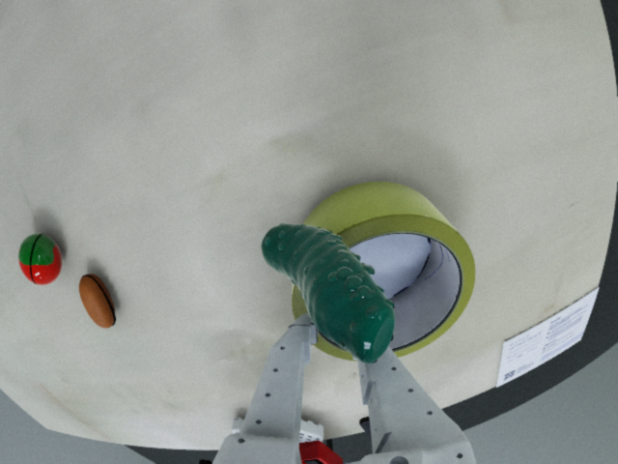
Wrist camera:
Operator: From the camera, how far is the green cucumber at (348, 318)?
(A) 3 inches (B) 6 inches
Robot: A
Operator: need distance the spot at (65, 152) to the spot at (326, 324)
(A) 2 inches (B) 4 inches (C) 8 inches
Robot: C
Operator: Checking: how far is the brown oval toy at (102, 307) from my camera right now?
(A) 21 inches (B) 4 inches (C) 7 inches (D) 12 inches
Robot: C
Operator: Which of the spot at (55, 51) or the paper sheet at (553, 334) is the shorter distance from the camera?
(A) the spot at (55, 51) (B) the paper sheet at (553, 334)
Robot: A
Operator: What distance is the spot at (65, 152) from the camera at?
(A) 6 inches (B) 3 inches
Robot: A
